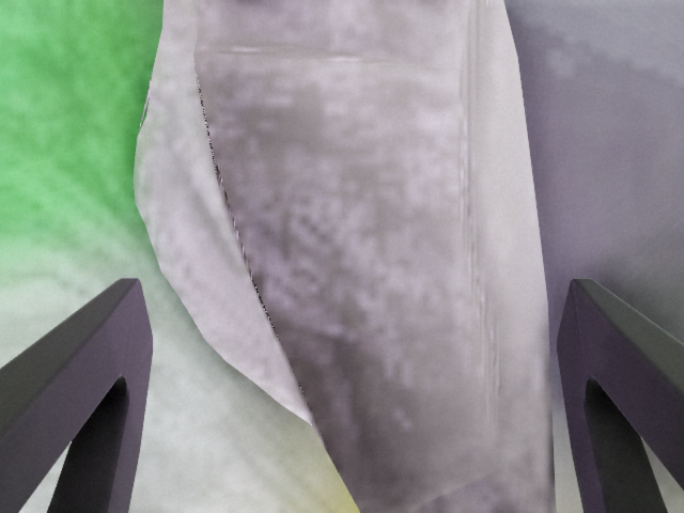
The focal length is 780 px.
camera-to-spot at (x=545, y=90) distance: 4 inches
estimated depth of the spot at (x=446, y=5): 3 inches
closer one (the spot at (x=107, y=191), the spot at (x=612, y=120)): the spot at (x=612, y=120)
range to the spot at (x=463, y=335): 3 inches
